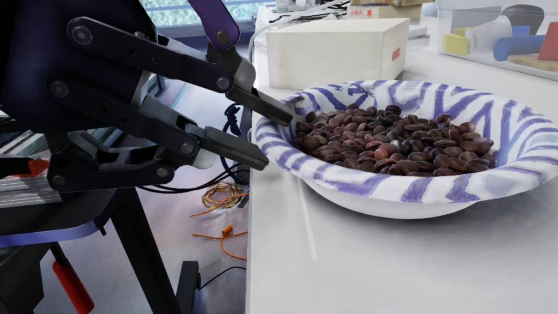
How far into the scene is the surface at (539, 263), counting from the camera? Report lengths in cm.
12 cm
How far from the camera would you say the white power cable seen at (250, 50) is? Report lengths in cm.
82 cm
Of the surface at (553, 246) and the surface at (80, 143), which has the smaller depth?
The surface at (553, 246)
Going by depth from the camera, is the surface at (390, 73) the nearer one relative to the surface at (145, 303)? True or false?
True
distance from camera to the surface at (468, 97)? Report lengths in cm.
19 cm
How far is it from the surface at (539, 263) over to the white power cable seen at (250, 50)? Report lengths in cm.
80 cm
